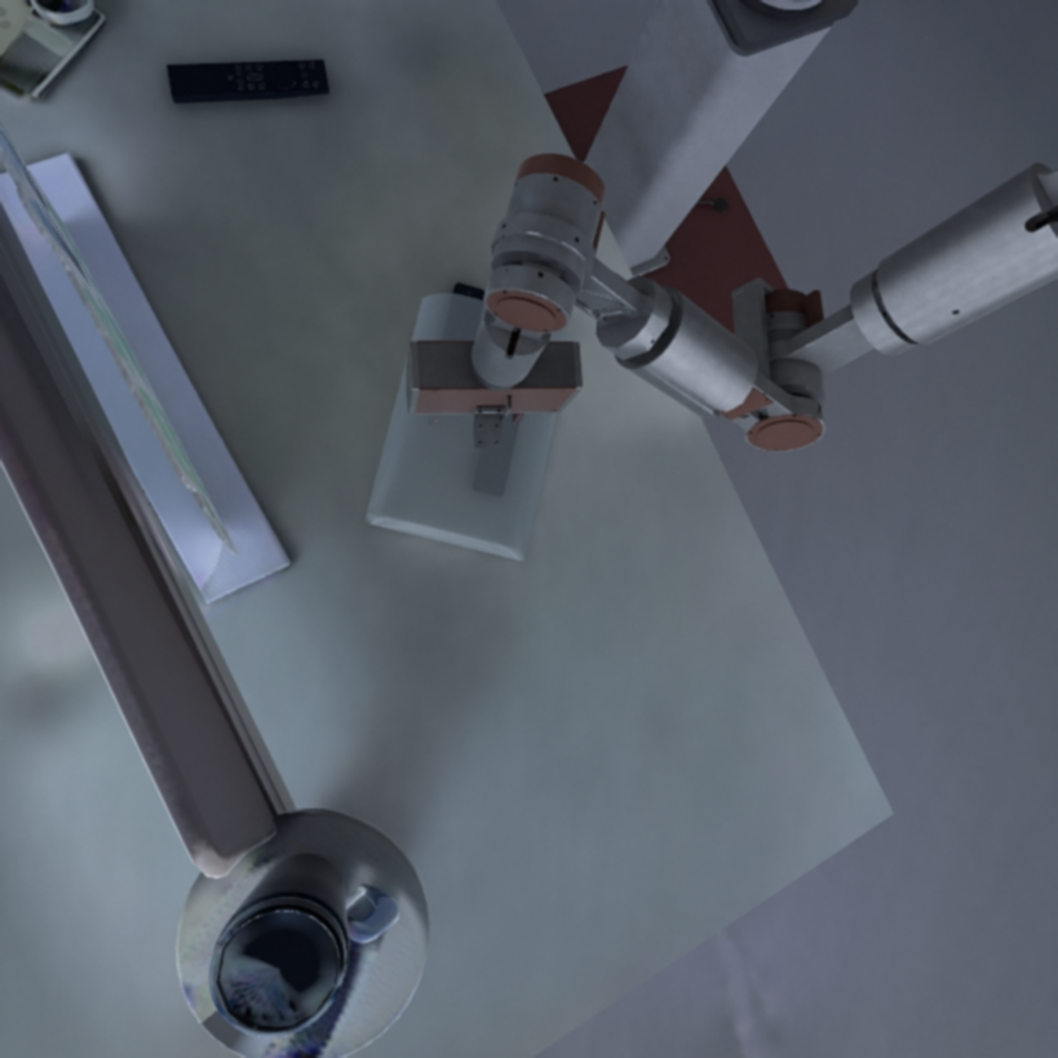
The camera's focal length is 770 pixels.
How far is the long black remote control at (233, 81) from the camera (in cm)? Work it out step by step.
True size ≈ 16.8 cm
Opposite edges: (169, 84), (327, 78)
Size in pixels = √((327 - 169)² + (84 - 78)²) = 158 px
Distance = focal length · true size / size in pixels = 770 · 16.8 / 158 = 81.9 cm
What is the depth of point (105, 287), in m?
0.81
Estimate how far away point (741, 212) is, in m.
1.47
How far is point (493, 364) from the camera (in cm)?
61.2
